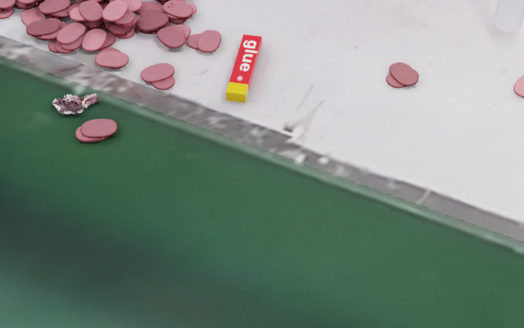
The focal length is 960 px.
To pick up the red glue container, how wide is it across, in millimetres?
22 mm.
